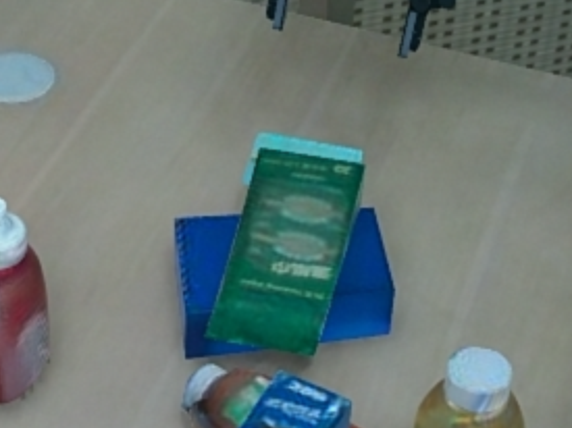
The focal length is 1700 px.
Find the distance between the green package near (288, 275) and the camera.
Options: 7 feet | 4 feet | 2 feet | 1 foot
4 feet

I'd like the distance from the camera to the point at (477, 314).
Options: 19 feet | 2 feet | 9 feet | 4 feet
4 feet

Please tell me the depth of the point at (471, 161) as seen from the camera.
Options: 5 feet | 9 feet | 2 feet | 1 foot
5 feet

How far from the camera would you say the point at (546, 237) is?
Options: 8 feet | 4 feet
4 feet

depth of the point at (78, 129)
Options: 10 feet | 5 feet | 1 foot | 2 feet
5 feet

